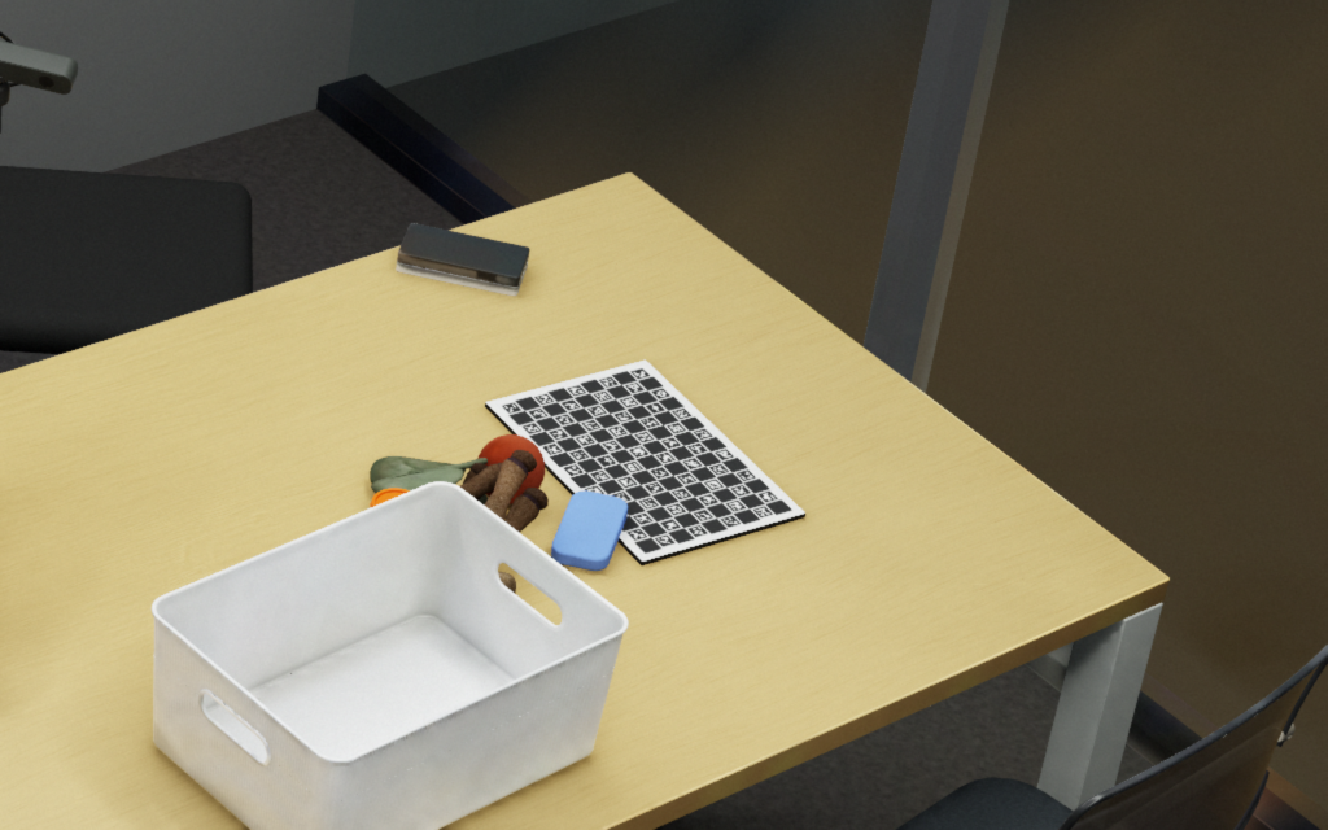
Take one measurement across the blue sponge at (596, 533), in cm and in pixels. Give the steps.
Actual size: about 6.4 cm
Endpoints: (561, 519), (617, 541)
Size in the image = sqrt((617 - 561)^2 + (541 - 519)^2) = 60 px
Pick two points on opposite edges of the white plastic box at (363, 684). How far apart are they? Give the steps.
Actual size: about 43.4 cm
Endpoints: (176, 764), (592, 589)
Size in the image = sqrt((592 - 176)^2 + (764 - 589)^2) = 451 px
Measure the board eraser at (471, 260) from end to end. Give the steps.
Actual size: about 14.5 cm
Endpoints: (401, 246), (525, 272)
Size in the image = sqrt((525 - 401)^2 + (272 - 246)^2) = 127 px
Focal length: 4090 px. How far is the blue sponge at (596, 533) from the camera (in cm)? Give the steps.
Depth = focal length * actual size / size in the image = 4090 * 6.4 / 60 = 436.3 cm
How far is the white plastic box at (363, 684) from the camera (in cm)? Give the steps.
Depth = focal length * actual size / size in the image = 4090 * 43.4 / 451 = 393.6 cm
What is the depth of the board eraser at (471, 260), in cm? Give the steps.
Depth = focal length * actual size / size in the image = 4090 * 14.5 / 127 = 467.0 cm
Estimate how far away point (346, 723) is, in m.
3.996
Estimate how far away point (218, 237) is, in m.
5.209
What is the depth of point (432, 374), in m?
4.514
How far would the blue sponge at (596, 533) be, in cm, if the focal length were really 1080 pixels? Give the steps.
Depth = focal length * actual size / size in the image = 1080 * 6.4 / 60 = 115.2 cm
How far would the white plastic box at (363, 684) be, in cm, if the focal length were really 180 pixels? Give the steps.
Depth = focal length * actual size / size in the image = 180 * 43.4 / 451 = 17.3 cm
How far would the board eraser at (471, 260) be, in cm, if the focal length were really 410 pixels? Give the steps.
Depth = focal length * actual size / size in the image = 410 * 14.5 / 127 = 46.8 cm
